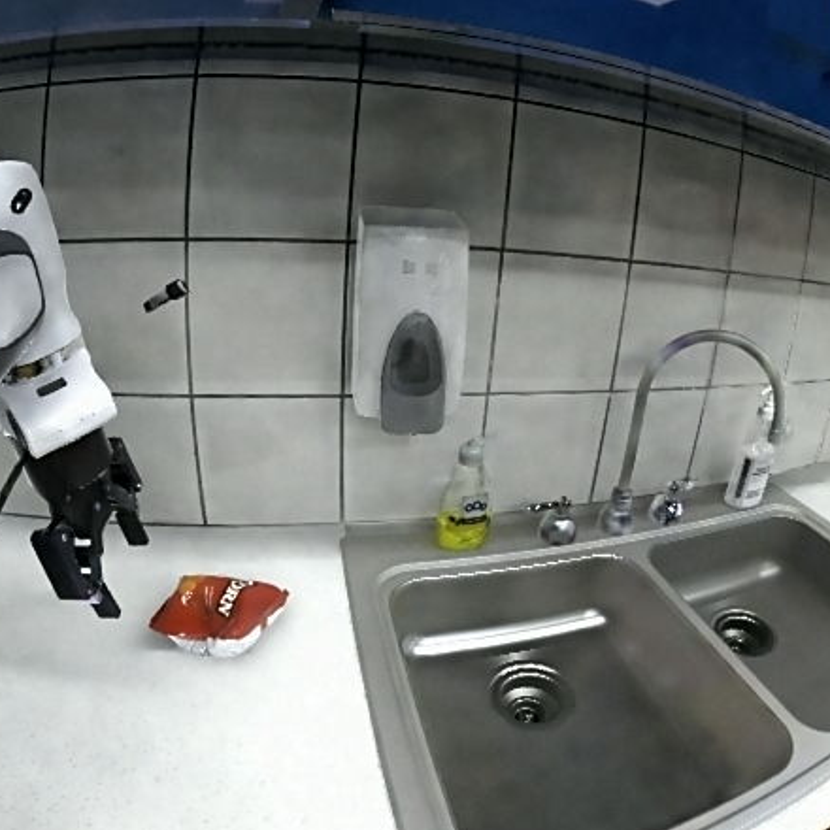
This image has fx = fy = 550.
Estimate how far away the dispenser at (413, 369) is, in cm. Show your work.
Actual size: about 15.1 cm
Opposite edges: (413, 311), (413, 442)
Size in the image = 442 - 311 = 131 px
Depth = focal length * actual size / size in the image = 550 * 15.1 / 131 = 63.4 cm
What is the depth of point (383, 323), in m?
0.61
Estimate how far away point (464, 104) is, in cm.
65.5
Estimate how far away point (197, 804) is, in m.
0.31
